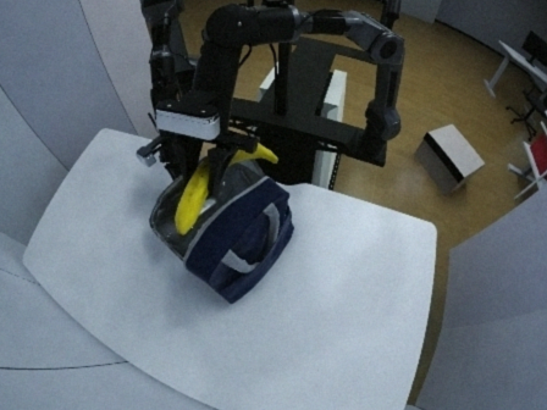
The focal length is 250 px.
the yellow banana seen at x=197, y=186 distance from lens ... 32.2cm
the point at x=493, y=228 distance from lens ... 91.1cm
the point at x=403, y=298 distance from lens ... 50.0cm
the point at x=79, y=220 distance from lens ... 58.7cm
